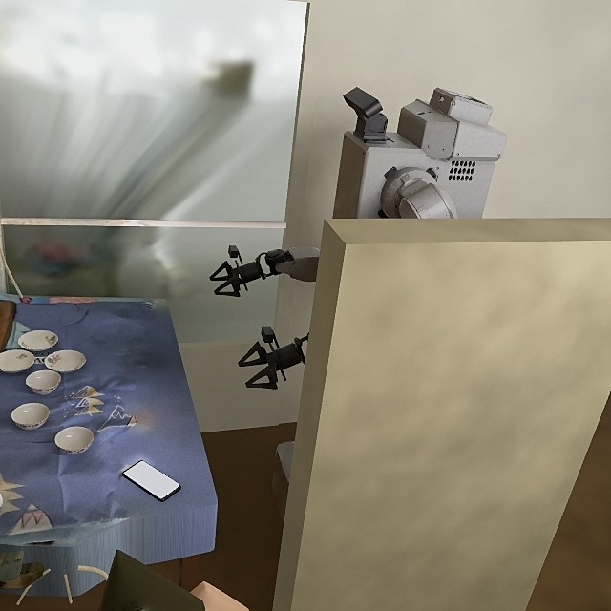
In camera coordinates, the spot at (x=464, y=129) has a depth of 1.7 metres.
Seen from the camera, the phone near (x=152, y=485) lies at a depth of 1.6 metres.
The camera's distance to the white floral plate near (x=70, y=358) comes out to 2.0 metres.
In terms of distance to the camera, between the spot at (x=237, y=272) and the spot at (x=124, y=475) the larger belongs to the spot at (x=237, y=272).
